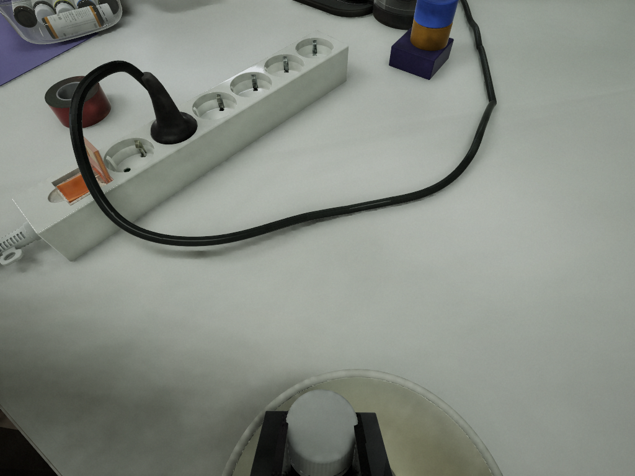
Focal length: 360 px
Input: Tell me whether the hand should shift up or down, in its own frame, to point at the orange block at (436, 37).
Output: Shift up.
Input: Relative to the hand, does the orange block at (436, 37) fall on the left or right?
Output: Easy: right.
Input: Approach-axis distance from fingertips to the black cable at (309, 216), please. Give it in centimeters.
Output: Roughly 18.1 cm ahead of the tips.
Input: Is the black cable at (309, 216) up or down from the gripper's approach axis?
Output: Go up.
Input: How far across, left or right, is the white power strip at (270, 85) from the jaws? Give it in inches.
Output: 1.8 in to the left, approximately.
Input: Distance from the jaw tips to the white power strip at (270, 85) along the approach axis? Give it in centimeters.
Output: Still 26.1 cm.
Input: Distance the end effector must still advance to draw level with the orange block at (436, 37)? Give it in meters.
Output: Approximately 0.296 m.
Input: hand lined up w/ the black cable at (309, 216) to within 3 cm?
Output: No.
